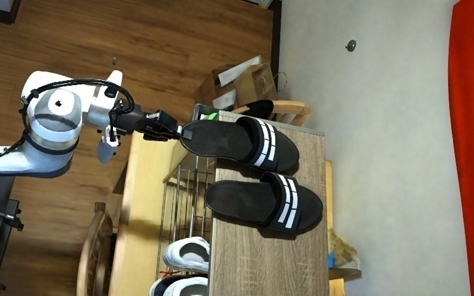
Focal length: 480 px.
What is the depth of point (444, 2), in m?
1.569
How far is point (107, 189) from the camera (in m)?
2.401
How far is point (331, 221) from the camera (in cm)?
191.6
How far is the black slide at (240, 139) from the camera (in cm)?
112.0
